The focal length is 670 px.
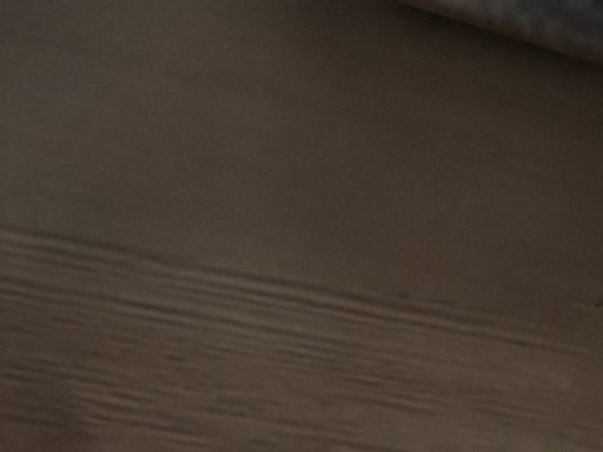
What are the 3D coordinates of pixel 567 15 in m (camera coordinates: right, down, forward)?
(0.045, -0.036, 0.114)

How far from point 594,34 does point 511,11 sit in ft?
0.051

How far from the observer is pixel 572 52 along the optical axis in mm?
119

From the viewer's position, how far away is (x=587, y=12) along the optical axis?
0.114 meters

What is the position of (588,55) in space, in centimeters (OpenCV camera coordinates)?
(5.1, -3.0, 11.9)

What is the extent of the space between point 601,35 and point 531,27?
1.2cm

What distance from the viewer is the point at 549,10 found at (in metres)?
0.113

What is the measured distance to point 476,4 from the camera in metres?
0.113

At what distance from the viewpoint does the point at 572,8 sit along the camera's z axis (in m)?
0.113

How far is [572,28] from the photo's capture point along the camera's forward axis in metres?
0.115

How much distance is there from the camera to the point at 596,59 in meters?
0.120

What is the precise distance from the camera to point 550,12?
0.372ft

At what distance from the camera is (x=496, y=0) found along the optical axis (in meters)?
0.112

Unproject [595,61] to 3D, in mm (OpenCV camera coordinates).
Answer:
(53, -30, 121)
